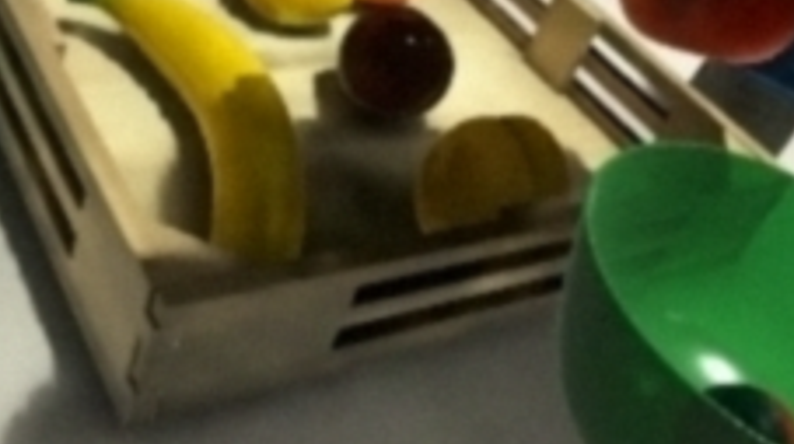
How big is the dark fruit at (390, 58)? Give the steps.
True size ≈ 5.2 cm
Endpoints: (353, 21), (436, 104)
Size in the image = √((436 - 353)² + (104 - 21)²) = 117 px
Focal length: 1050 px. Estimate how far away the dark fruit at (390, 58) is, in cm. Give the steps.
Distance from the camera = focal length × true size / size in the image = 1050 × 5.2 / 117 = 46.7 cm
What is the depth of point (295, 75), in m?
0.488
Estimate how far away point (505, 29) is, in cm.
58.6
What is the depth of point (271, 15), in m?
0.506
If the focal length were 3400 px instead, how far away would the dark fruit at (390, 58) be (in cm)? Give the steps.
Distance from the camera = focal length × true size / size in the image = 3400 × 5.2 / 117 = 151.1 cm
